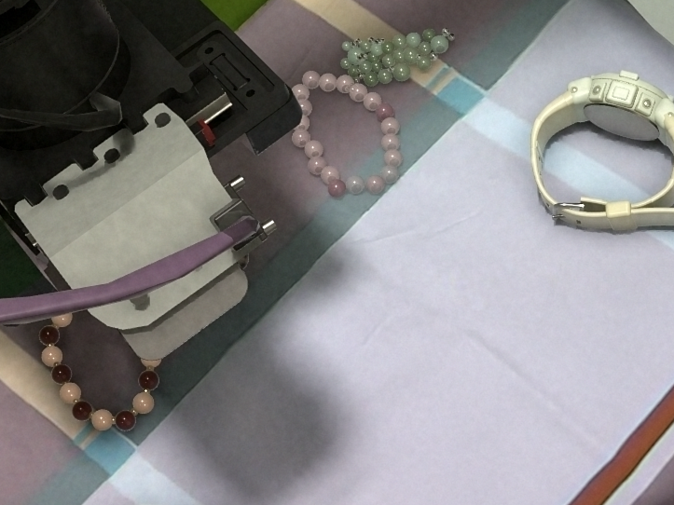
<question>How far into the scene is the surface at (x=530, y=471), counting from the camera (centimetres)?</question>
<answer>~66.9 cm</answer>
<question>Measure the straight-line distance from the surface at (x=181, y=451) to the surface at (x=161, y=19). Use centimetres.</question>
<answer>~17.1 cm</answer>
<question>distance from camera to the red cream bead bracelet near (x=72, y=397) (centimetres)?</question>
<answer>~71.2 cm</answer>
